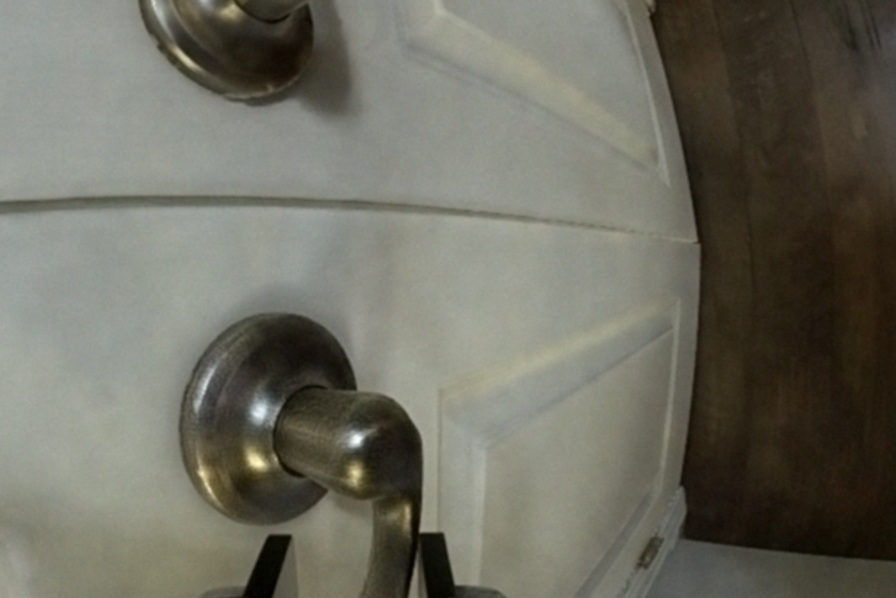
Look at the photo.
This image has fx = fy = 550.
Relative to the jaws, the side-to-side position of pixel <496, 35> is 77 mm right.
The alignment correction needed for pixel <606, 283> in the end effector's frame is 187 mm right and 80 mm up.
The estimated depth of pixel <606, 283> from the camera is 411 mm.
